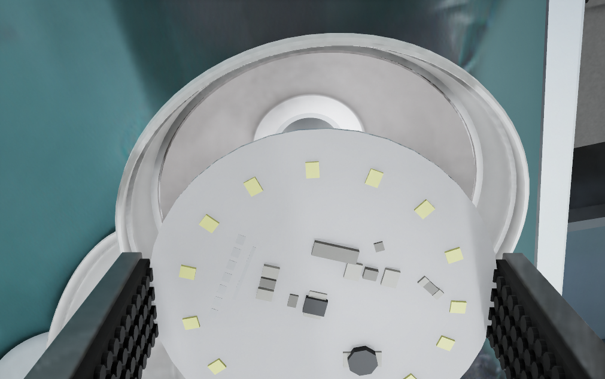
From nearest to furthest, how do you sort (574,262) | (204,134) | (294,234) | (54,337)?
(294,234), (204,134), (54,337), (574,262)

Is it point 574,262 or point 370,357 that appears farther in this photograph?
point 574,262

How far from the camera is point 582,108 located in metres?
0.737

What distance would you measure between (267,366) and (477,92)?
0.286 feet

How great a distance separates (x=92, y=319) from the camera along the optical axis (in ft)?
0.362

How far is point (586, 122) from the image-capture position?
2.456ft

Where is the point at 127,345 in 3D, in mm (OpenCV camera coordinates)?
(-34, 30, 116)

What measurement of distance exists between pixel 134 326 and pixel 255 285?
2.8cm

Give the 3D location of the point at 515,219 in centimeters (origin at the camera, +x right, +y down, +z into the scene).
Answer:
(6.4, 0.9, 18.2)

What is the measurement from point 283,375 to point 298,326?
14mm

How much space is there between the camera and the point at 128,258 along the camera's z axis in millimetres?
134

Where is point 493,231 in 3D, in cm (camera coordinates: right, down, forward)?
(6.0, 1.3, 19.1)

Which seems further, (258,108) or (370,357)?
(258,108)

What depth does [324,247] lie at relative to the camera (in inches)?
5.16

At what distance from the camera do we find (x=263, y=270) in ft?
0.437

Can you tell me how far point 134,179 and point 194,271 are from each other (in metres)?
0.042

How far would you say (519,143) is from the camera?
16.3 centimetres

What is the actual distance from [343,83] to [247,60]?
0.057 meters

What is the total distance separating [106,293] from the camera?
0.119 metres

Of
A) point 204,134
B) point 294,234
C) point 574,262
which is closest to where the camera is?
point 294,234

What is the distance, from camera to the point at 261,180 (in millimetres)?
127

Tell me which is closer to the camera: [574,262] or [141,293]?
[141,293]

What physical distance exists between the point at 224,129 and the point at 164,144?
1.07 inches
